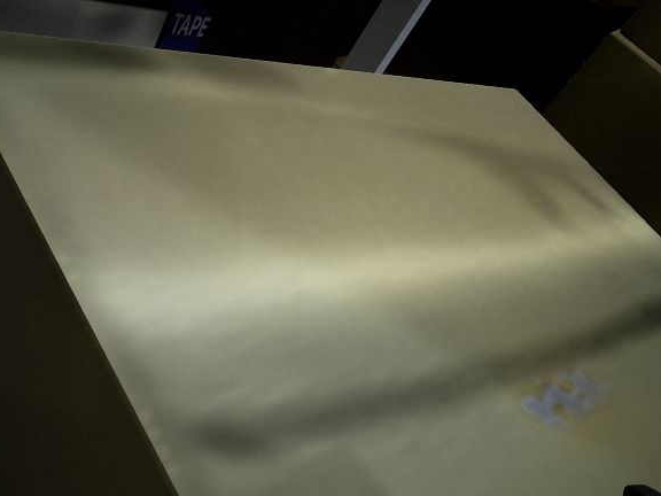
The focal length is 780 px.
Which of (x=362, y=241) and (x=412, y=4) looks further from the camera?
(x=412, y=4)

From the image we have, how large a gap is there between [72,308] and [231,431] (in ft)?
0.119

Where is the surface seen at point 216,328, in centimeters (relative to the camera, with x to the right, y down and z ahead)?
(-2.2, 1.6, 15.3)

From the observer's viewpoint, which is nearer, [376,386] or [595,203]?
[376,386]

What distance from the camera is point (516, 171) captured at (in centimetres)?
28.9

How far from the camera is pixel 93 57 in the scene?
197 millimetres

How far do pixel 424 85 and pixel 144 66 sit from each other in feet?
0.420

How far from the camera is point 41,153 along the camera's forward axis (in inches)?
6.40

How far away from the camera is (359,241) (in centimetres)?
20.1

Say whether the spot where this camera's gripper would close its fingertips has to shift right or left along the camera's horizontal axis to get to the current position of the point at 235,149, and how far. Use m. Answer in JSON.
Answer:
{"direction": "left", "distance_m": 0.022}

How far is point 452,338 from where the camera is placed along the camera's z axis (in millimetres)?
193

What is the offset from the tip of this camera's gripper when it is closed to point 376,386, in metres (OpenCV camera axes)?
(0.012, -0.011, 0.051)

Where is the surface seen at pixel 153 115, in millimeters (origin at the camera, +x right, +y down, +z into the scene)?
(-44, -33, 193)

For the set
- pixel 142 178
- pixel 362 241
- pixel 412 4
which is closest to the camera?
pixel 142 178

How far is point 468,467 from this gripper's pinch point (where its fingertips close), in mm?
58

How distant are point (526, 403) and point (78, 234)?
0.111m

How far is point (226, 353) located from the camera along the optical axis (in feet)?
0.492

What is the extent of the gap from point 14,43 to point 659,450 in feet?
0.626

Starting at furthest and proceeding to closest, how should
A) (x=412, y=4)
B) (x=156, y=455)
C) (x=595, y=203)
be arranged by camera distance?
1. (x=412, y=4)
2. (x=595, y=203)
3. (x=156, y=455)

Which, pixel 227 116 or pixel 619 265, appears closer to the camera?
pixel 227 116

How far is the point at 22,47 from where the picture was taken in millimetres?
185

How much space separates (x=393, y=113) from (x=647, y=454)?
0.438 feet

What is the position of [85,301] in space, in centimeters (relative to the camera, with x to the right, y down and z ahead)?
(-4.4, 1.0, 14.1)

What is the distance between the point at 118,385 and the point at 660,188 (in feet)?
1.730

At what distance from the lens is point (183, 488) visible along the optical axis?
12.5 cm

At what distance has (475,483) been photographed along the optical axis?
0.526 feet
